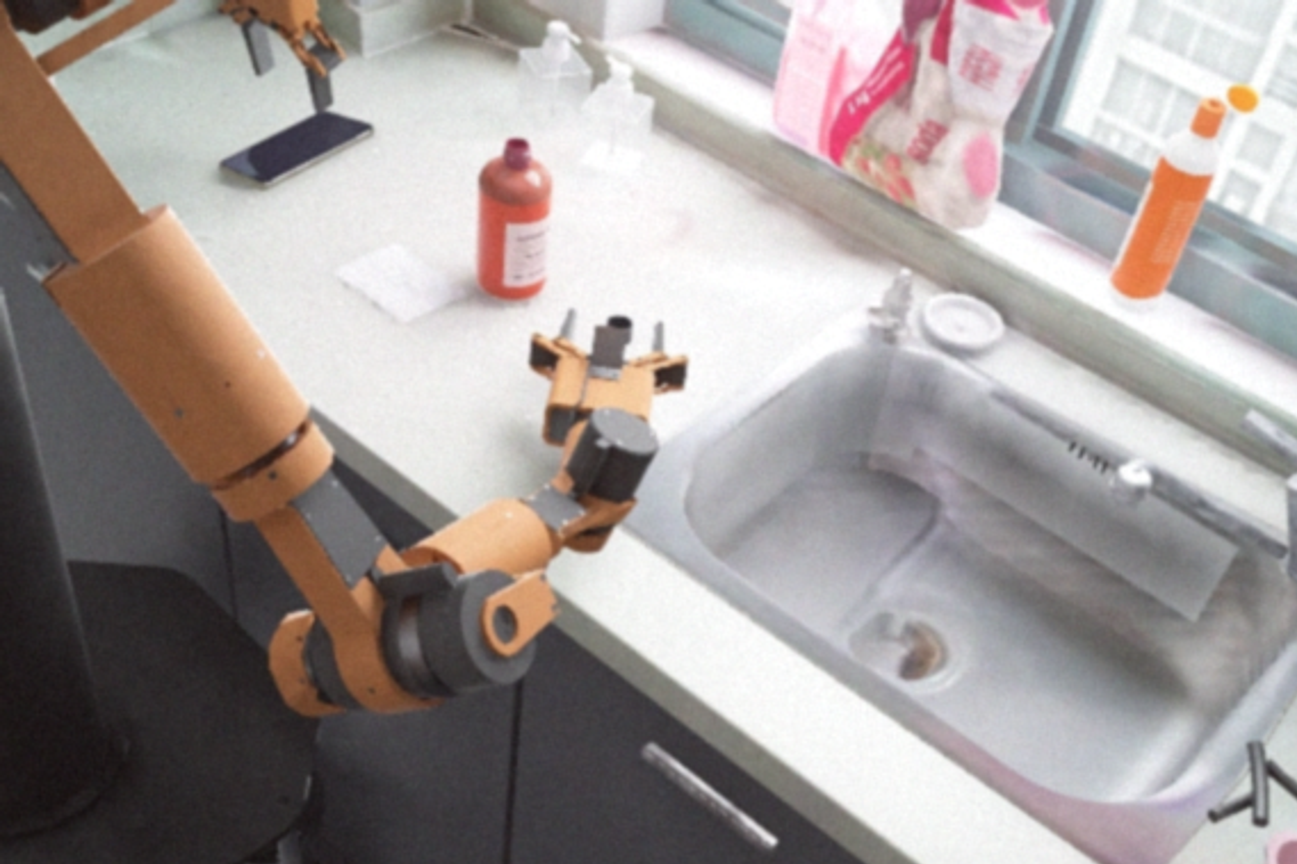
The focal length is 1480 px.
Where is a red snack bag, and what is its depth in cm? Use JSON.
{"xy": [944, 101], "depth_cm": 148.4}
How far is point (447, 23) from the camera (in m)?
1.805
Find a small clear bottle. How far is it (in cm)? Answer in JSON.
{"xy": [539, 94], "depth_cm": 162.5}
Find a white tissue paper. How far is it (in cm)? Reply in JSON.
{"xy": [409, 299], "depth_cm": 140.4}
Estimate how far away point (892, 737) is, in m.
1.117
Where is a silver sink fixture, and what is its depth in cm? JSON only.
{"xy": [883, 320], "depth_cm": 139.3}
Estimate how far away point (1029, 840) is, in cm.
106.8
